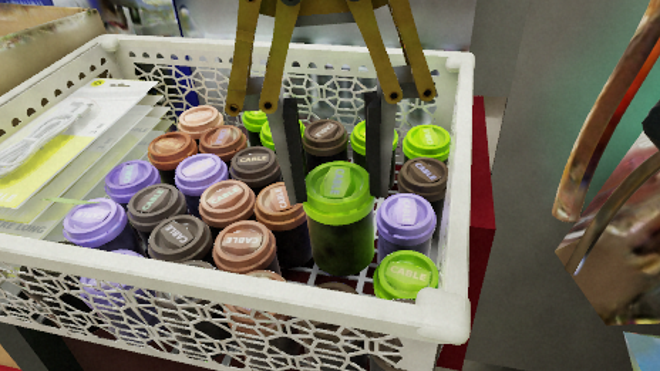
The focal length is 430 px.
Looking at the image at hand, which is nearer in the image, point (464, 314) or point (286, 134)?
point (464, 314)

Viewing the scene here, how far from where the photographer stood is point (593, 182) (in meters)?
0.781

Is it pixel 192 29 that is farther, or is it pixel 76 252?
pixel 192 29

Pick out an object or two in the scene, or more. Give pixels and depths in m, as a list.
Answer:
- green tube [336,212]: 0.272 m
- unopened pack [90,117]: 0.426 m
- white basket [417,324]: 0.209 m

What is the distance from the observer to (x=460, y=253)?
23.8cm

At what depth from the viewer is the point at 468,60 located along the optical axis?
41.4 centimetres

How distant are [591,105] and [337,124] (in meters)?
0.494

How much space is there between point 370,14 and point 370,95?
5.7cm

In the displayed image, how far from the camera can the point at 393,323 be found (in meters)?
0.212

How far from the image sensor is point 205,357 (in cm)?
34.6

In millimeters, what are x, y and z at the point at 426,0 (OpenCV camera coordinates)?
(101, -194, 445)

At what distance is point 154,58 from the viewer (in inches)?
20.51

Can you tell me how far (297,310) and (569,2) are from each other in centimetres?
64.5

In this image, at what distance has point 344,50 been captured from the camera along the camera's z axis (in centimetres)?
45.1

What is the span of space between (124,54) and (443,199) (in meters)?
0.417

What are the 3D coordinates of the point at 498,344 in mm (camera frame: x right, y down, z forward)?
(441, 416, 1104)

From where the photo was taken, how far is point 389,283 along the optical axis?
311mm
